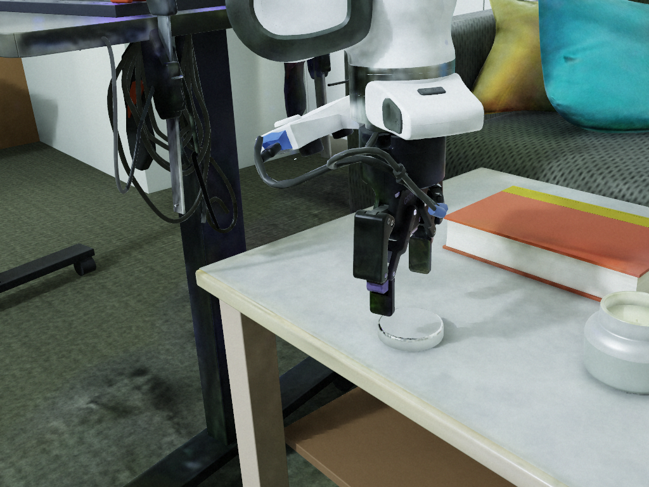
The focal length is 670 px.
Find the depth of the spot at (566, 4).
Answer:
1.32 m
Quick one: depth of the red book @ (573, 229)?
Answer:
0.76 m
Depth estimate for the silver candle lid @ (407, 337), please.
Answer:
0.62 m
